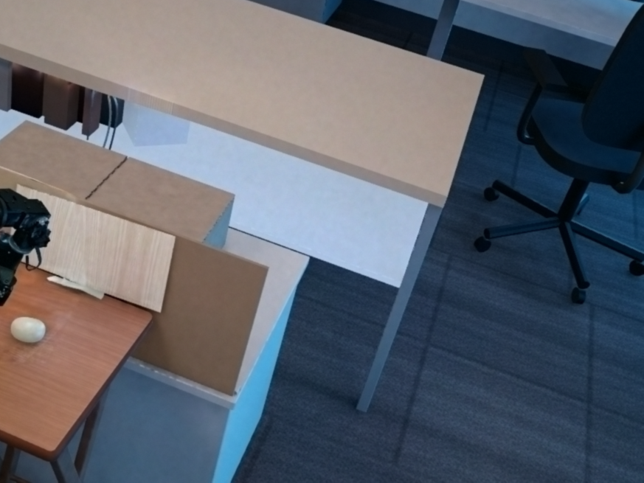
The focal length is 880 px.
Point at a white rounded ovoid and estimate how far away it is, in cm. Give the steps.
Position in the image: (30, 332)
Edges: (11, 329), (44, 329)
Size in pixels = 44 - 11 = 33 px
True size ~ 5.3 cm
Depth = focal length * true size / size in pixels = 880 * 5.3 / 33 = 141.3 cm
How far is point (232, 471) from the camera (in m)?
2.014
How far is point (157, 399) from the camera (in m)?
1.660
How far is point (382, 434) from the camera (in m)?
2.341
